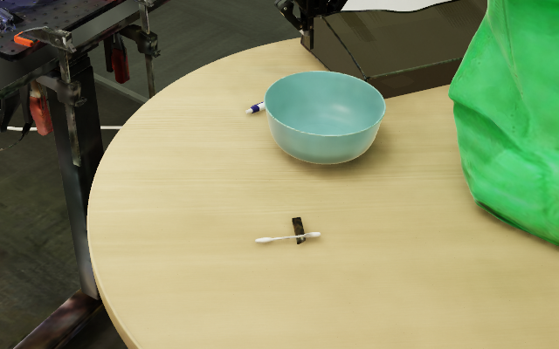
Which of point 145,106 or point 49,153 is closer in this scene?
point 145,106

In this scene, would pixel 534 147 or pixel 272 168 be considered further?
pixel 272 168

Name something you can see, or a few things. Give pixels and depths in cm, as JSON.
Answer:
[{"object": "teal bowl", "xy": [320, 118], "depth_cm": 115.9}, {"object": "cotton swab", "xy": [265, 238], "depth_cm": 94.0}]

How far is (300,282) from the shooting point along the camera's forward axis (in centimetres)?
89.3

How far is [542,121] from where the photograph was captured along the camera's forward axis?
0.906m

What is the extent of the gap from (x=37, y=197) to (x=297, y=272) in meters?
1.422

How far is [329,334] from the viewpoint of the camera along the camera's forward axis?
0.832 meters

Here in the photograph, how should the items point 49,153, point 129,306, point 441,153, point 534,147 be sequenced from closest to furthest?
point 129,306, point 534,147, point 441,153, point 49,153

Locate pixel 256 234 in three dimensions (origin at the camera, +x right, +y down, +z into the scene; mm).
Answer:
(-29, 74, 956)

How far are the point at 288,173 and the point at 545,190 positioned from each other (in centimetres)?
33.5

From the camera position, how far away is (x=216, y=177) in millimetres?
1044

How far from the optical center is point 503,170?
0.941 meters

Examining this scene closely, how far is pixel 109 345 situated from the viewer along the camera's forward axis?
1.740 metres

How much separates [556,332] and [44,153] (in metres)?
1.791

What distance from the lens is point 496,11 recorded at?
3.086 ft

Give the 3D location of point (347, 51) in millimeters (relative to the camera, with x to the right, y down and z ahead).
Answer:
(105, -191, 1197)

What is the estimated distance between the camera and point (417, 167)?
3.534 feet

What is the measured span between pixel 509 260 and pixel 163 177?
0.459 meters
